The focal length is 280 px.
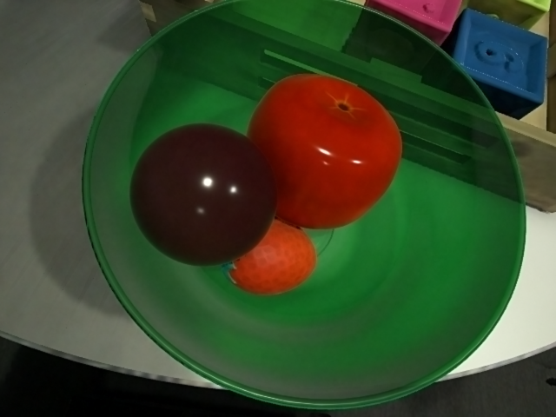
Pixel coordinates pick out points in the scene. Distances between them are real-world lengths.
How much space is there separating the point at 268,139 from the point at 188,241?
0.051 metres

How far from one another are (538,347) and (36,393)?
1.038 m

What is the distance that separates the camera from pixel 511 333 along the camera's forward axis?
6.65 inches

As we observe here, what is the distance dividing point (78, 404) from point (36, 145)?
2.443 ft

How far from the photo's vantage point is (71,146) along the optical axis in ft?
0.576

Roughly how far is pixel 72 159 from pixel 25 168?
2.6 centimetres

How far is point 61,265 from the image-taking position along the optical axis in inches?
6.03

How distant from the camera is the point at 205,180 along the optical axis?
8.5 cm

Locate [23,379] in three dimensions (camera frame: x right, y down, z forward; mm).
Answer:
(-666, 446, 729)

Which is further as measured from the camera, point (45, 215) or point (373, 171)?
point (45, 215)

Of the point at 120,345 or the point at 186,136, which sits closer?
the point at 186,136

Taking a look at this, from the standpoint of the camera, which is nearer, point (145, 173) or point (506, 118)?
point (145, 173)

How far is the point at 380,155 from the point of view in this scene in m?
0.111

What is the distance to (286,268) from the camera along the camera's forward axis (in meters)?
0.125

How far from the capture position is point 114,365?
5.55 inches

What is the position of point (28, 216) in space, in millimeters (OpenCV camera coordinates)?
(-143, 5, 159)

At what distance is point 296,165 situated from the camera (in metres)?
0.108

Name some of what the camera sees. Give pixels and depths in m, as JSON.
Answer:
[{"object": "dark plum", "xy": [215, 221], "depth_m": 0.087}, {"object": "red fruit", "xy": [354, 152], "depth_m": 0.106}]
